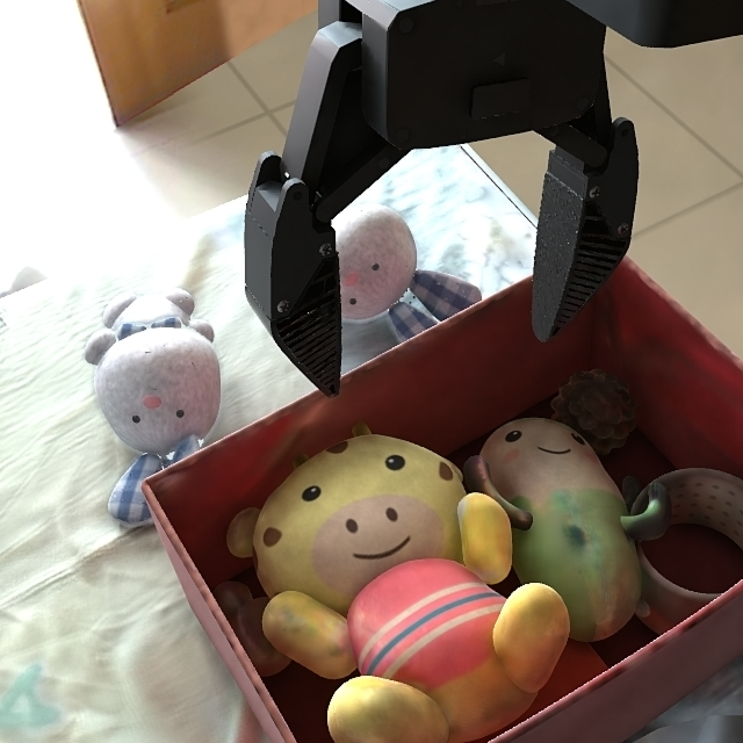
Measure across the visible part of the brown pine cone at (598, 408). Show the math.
Actual size ≈ 4.9 cm
Edges: (562, 381), (629, 432)
Size in pixels = √((629 - 562)² + (432 - 381)²) = 84 px
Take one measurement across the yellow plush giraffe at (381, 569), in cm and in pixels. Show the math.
Actual size ≈ 16.5 cm
Edges: (305, 453), (490, 733)
Size in pixels = √((490 - 305)² + (733 - 453)²) = 336 px
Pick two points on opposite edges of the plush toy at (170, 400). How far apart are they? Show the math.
Actual size ≈ 7.8 cm
Edges: (97, 414), (225, 391)
Size in pixels = √((225 - 97)² + (414 - 391)²) = 130 px
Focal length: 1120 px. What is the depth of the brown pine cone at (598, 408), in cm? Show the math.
Depth = focal length × actual size / size in pixels = 1120 × 4.9 / 84 = 65.3 cm
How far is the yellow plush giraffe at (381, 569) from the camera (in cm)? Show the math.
Depth = focal length × actual size / size in pixels = 1120 × 16.5 / 336 = 55.0 cm
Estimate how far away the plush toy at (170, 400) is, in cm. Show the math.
Depth = focal length × actual size / size in pixels = 1120 × 7.8 / 130 = 67.2 cm
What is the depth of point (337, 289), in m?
0.39
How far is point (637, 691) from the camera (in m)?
0.51
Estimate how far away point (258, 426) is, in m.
0.55
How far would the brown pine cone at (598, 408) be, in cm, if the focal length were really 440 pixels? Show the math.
Depth = focal length × actual size / size in pixels = 440 × 4.9 / 84 = 25.7 cm
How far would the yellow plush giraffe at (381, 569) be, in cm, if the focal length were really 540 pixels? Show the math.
Depth = focal length × actual size / size in pixels = 540 × 16.5 / 336 = 26.5 cm
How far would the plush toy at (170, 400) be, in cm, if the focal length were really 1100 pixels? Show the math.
Depth = focal length × actual size / size in pixels = 1100 × 7.8 / 130 = 66.0 cm
